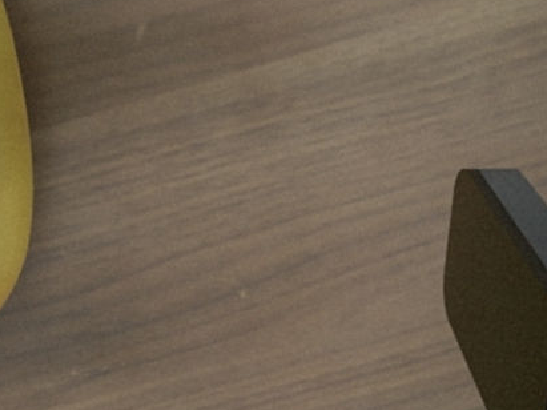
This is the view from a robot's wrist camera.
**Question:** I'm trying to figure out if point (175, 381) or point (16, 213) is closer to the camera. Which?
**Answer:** point (16, 213)

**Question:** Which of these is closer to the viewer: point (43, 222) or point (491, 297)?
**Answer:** point (491, 297)

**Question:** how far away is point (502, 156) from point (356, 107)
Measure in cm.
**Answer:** 5.2cm

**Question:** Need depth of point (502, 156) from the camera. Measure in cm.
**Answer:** 28.5cm

